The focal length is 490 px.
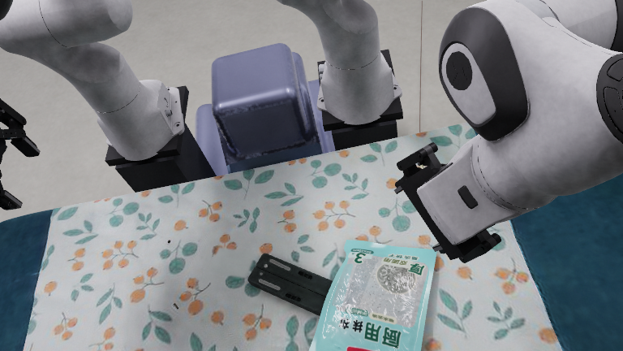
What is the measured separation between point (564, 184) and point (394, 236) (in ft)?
1.68

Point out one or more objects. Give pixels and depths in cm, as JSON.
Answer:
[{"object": "black folded stand", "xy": [285, 278], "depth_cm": 85.2}]

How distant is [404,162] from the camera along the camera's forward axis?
590mm

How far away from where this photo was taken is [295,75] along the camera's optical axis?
3.844 feet

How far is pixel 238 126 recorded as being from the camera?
1.15 metres

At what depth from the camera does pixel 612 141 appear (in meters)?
0.33

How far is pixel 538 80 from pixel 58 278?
3.072 feet

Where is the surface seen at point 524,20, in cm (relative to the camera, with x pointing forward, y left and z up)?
(37.2, -16.3, 11.8)

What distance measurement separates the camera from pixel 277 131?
1.19m

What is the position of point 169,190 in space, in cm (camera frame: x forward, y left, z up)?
(103.5, 30.3, -3.2)

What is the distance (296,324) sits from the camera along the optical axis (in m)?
0.81

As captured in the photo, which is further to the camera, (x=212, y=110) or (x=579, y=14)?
(x=212, y=110)

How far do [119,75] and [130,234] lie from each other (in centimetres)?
31.7

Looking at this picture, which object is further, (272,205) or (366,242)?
(272,205)

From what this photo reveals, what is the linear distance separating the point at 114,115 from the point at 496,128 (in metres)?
0.82

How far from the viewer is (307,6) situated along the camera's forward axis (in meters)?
0.81

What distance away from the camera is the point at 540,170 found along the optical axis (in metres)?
0.38

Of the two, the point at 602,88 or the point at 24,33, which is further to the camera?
the point at 24,33
